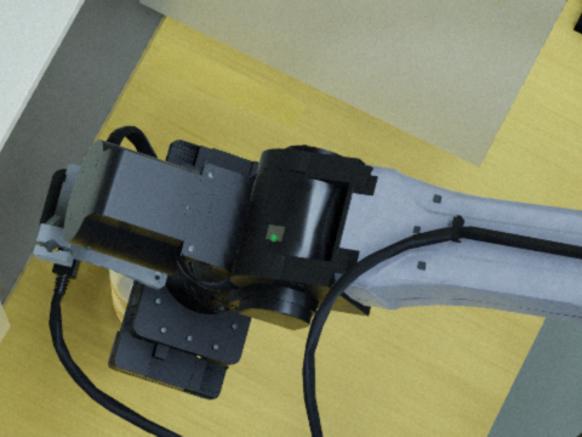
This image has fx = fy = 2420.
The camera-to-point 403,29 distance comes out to 1.45m.
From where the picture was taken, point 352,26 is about 1.49m away.
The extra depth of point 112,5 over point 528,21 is 0.33m.
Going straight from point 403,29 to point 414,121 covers 0.18m.
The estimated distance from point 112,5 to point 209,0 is 0.11m.
